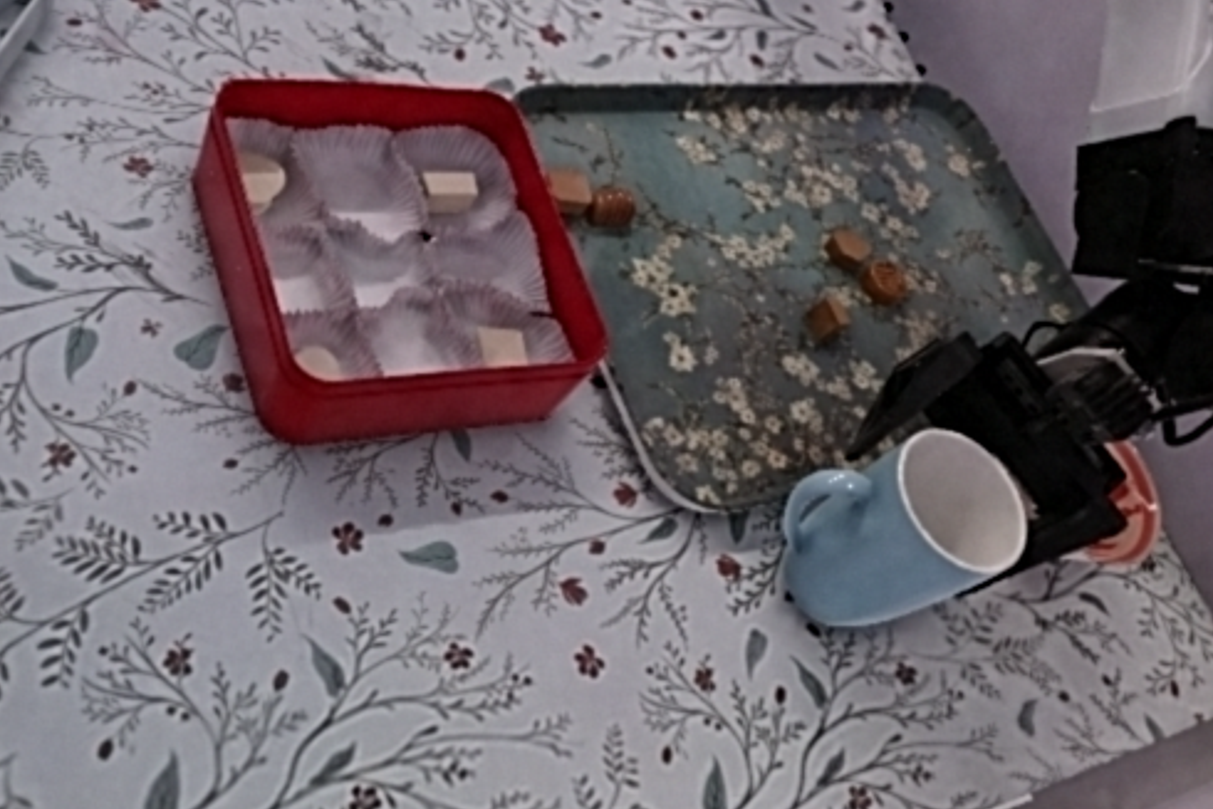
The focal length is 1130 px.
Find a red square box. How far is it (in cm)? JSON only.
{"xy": [298, 402], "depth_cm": 54.4}
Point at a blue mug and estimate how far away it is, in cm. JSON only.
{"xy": [850, 545], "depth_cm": 60.0}
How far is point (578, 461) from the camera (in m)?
0.644
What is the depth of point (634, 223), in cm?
72.8
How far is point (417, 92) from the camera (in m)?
0.632
